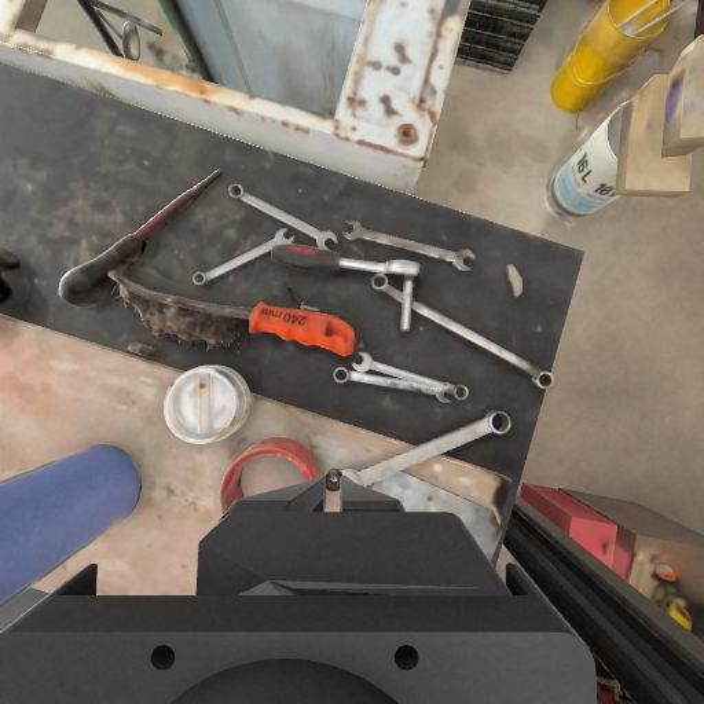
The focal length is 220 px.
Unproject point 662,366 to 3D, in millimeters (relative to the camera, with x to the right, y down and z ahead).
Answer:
(1434, 67, 1037)

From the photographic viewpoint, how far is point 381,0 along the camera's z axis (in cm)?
25.2

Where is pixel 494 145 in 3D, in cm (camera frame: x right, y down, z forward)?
(68.4, -99.4, 107.7)

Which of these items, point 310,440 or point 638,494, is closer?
point 310,440

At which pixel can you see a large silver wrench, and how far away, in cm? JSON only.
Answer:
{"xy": [466, 432], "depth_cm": 21.1}

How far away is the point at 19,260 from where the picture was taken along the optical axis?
22.2 centimetres

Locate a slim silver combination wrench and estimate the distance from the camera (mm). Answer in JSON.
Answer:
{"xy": [245, 197], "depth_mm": 227}

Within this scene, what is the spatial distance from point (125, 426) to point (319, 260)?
238 mm

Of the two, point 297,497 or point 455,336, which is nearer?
point 297,497

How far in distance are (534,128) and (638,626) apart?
1.720 meters

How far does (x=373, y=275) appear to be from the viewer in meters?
0.221

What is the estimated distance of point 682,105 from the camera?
615 mm

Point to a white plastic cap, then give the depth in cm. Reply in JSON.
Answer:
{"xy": [212, 409], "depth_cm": 19.7}

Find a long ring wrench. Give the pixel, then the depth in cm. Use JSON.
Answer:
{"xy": [479, 343], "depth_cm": 22.1}

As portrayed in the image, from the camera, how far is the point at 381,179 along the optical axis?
276 mm

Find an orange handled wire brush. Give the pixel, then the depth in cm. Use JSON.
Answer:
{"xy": [178, 312], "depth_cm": 20.6}

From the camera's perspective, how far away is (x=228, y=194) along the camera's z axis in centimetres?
23.1

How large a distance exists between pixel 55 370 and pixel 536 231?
1.547m

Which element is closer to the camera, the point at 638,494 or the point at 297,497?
the point at 297,497

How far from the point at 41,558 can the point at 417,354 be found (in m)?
0.300

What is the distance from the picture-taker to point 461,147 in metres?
1.075

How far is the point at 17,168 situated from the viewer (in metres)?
0.230
